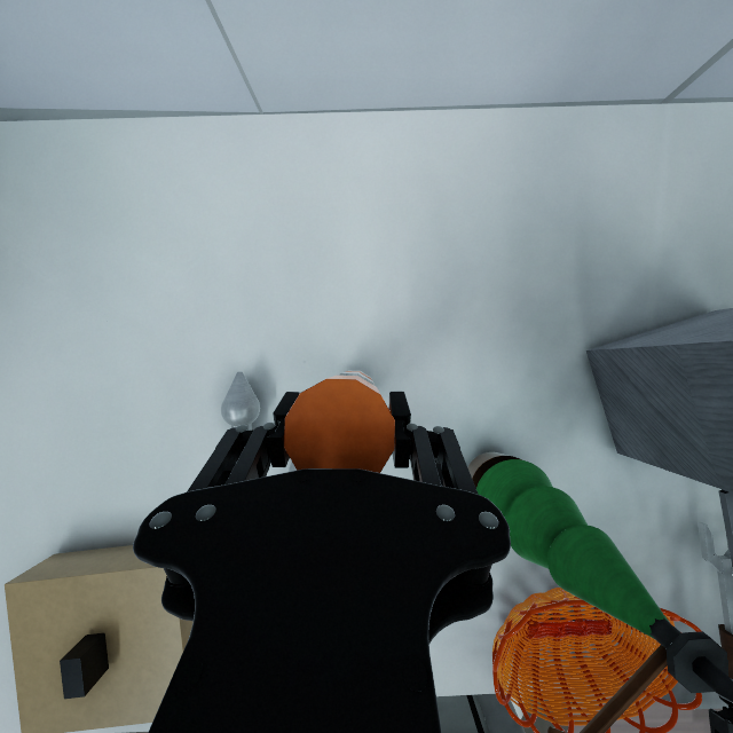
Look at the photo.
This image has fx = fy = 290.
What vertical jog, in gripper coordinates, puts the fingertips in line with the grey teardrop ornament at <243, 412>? 6.5 centimeters down
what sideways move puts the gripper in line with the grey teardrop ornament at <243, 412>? 9.6 centimeters left
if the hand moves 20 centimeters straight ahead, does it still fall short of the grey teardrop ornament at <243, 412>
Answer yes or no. no
